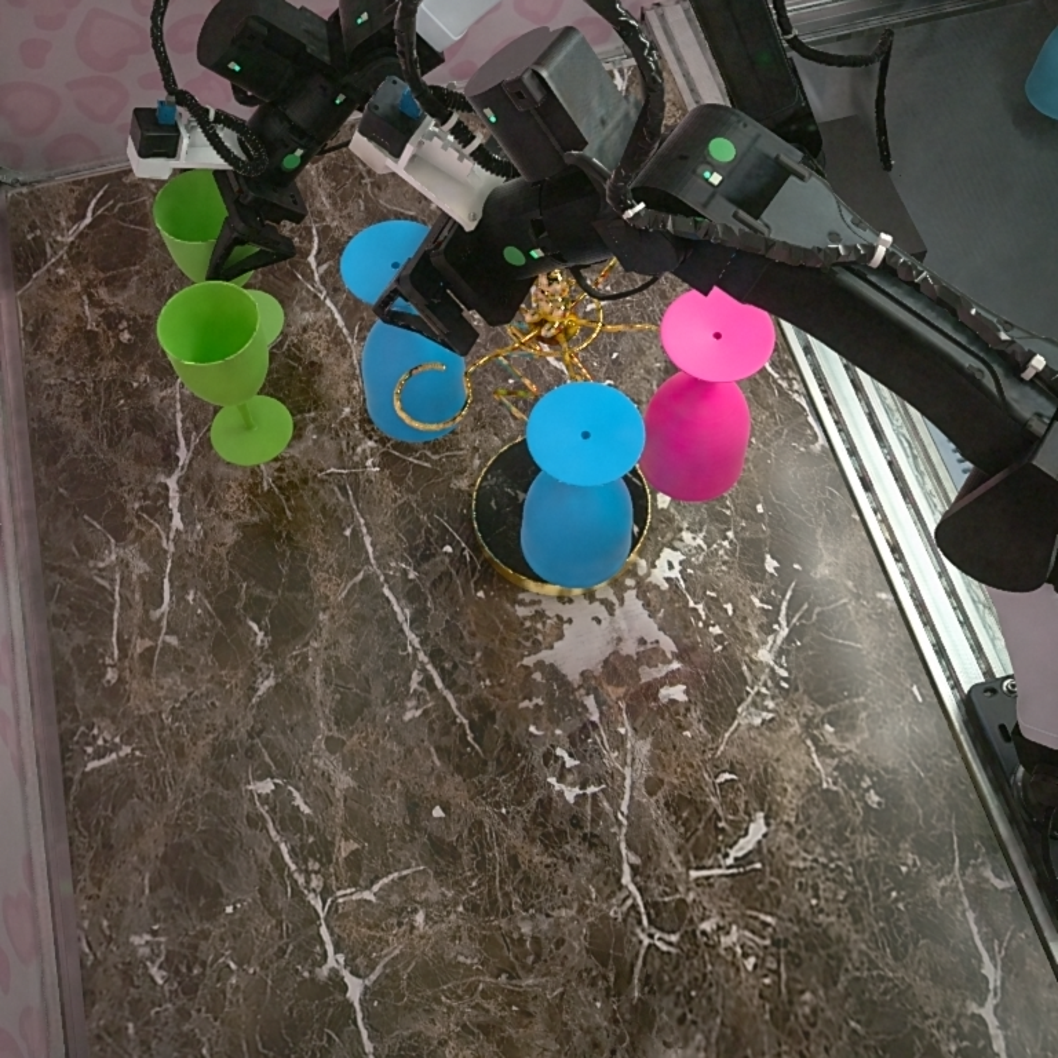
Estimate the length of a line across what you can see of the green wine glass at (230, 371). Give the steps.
True span ~ 6.9 cm
Edges: (192, 391), (268, 353)
Span in pixels = sqrt((268 - 192)**2 + (391 - 353)**2) = 85 px
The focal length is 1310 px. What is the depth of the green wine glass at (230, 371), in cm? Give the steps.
Distance from the camera = focal length * true span / span in pixels = 1310 * 6.9 / 85 = 106.3 cm
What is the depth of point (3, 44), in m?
1.27
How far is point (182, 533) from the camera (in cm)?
115.3
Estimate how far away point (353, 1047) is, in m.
0.96
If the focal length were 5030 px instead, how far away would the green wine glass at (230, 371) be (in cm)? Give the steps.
Distance from the camera = focal length * true span / span in pixels = 5030 * 6.9 / 85 = 408.3 cm
